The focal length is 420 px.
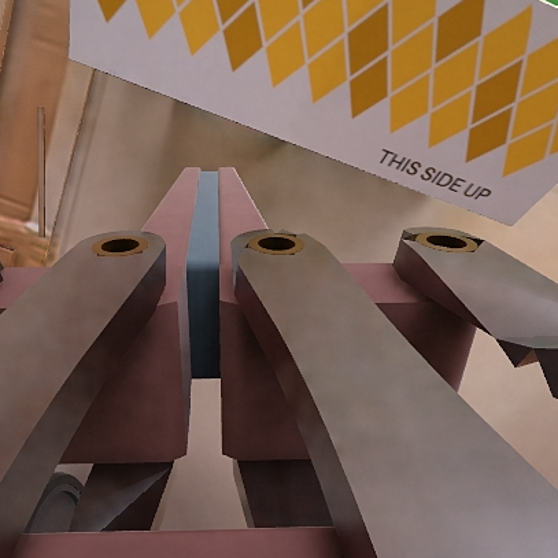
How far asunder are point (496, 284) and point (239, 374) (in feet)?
0.086

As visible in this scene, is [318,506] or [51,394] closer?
[51,394]

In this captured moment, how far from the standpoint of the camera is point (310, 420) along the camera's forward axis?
0.025 meters

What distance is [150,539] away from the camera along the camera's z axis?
0.021 meters

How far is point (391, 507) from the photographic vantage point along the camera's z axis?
18 millimetres

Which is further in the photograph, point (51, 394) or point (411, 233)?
point (411, 233)

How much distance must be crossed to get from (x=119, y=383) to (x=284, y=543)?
1.15 inches

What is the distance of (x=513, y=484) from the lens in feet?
0.066

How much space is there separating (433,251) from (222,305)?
2.2 cm

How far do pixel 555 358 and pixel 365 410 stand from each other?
1.6 cm

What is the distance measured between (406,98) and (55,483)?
47.2 centimetres

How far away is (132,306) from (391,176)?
256 millimetres

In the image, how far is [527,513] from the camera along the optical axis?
1.9 cm

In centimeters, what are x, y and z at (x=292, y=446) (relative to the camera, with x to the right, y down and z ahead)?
(0.1, 2.0, 5.2)

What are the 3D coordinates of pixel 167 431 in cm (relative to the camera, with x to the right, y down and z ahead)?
(-1.3, 1.8, 4.8)

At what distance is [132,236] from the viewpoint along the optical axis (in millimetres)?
45

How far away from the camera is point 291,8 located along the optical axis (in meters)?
0.206

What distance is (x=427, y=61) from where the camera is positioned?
221 mm

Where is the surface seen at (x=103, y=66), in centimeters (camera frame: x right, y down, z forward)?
(-10.2, -12.3, 22.9)

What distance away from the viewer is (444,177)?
26.7cm
